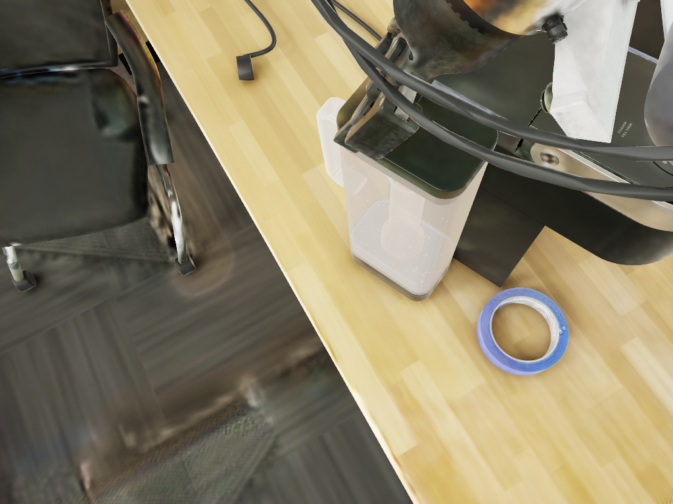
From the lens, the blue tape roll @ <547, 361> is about 63.6 cm away.
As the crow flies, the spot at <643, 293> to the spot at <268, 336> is 96.7 cm.
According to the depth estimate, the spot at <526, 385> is 65.2 cm from the camera.
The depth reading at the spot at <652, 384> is 64.3 cm.
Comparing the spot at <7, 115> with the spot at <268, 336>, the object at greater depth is the spot at <268, 336>.
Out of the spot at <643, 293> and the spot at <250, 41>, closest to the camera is the spot at <643, 293>.
